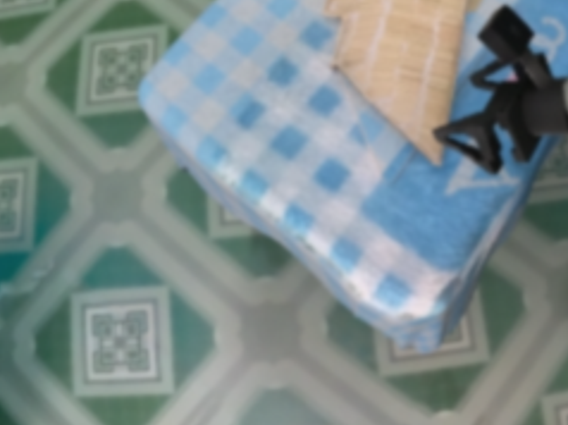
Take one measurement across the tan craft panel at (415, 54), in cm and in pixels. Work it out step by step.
Actual size ≈ 15.9 cm
Edge pixels: (336, 42), (458, 62)
Apparent size = √((458 − 336)² + (62 − 42)²) = 124 px
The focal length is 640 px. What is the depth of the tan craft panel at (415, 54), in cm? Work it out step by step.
Distance = focal length × actual size ÷ apparent size = 640 × 15.9 ÷ 124 = 82.1 cm
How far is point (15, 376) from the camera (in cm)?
114.4
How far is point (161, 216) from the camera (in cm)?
130.3
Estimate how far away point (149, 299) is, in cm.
123.1
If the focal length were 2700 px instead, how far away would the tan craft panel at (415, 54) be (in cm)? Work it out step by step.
Distance = focal length × actual size ÷ apparent size = 2700 × 15.9 ÷ 124 = 346.2 cm
